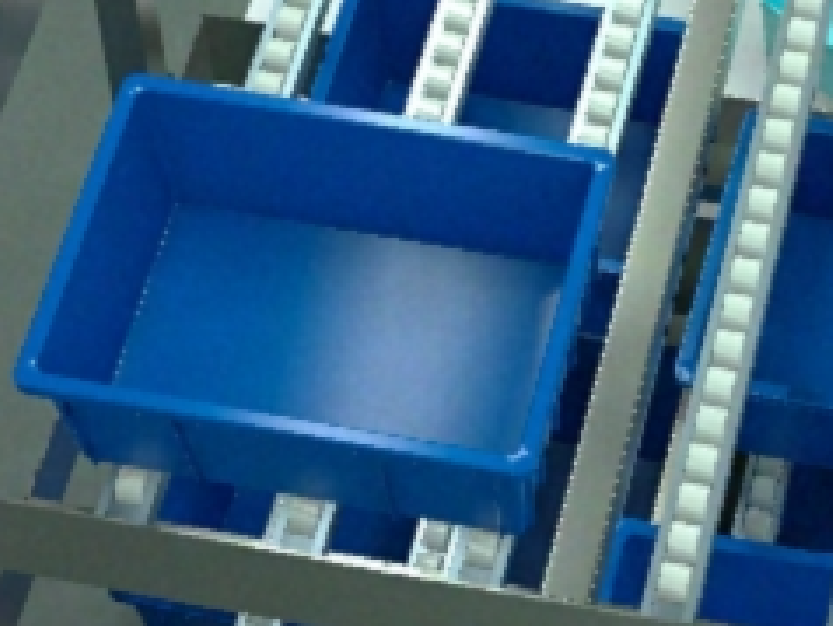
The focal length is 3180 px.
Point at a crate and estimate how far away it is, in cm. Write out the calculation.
Pixel: (257, 218)
Opposite edges: (56, 257), (577, 347)
Size in the image = √((577 − 56)² + (347 − 257)²) = 529 px
True size ≈ 40.6 cm
Distance = focal length × true size / size in the image = 3180 × 40.6 / 529 = 244.1 cm
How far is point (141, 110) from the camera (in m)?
2.516
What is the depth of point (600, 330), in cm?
308.9
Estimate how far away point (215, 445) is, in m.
2.405
